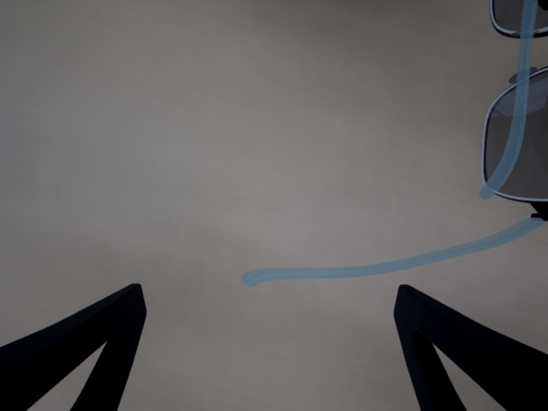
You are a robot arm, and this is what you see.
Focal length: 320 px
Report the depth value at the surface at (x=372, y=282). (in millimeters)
223
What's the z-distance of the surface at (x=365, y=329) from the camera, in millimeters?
221
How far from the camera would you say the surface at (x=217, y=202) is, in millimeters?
223
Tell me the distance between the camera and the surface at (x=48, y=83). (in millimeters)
224
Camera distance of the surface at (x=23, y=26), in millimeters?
226
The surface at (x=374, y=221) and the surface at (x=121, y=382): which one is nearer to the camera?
surface at (x=121, y=382)
